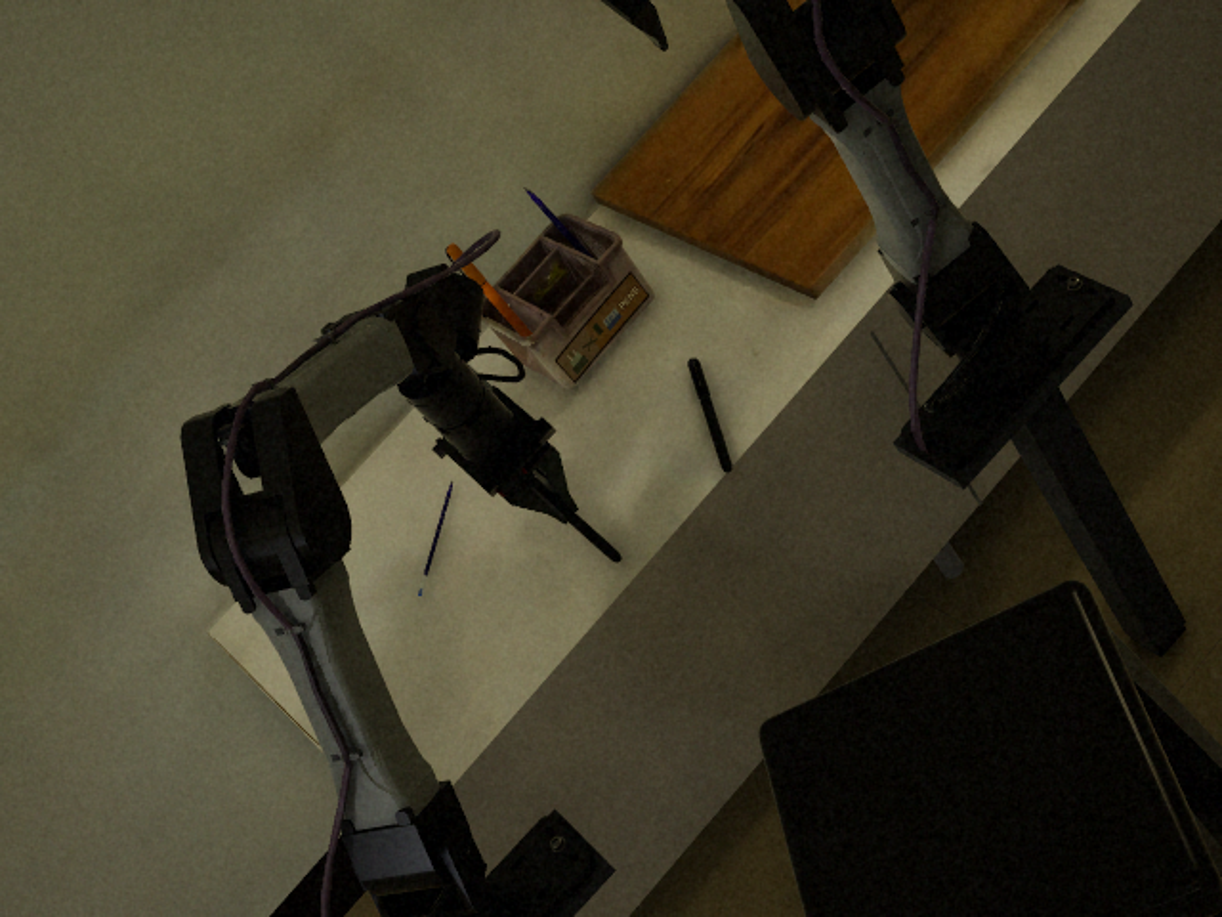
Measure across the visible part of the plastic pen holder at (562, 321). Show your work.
True span ≈ 12.7 cm
Edge pixels: (521, 254), (615, 339)
Apparent span = √((615 − 521)² + (339 − 254)²) = 127 px
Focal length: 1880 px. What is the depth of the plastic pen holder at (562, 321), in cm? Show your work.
Distance = focal length × true span / apparent span = 1880 × 12.7 / 127 = 188.0 cm
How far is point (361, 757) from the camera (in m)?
1.36
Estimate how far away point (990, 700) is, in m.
1.38
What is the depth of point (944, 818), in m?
1.34
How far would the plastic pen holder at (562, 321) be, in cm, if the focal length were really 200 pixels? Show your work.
Distance = focal length × true span / apparent span = 200 × 12.7 / 127 = 20.0 cm
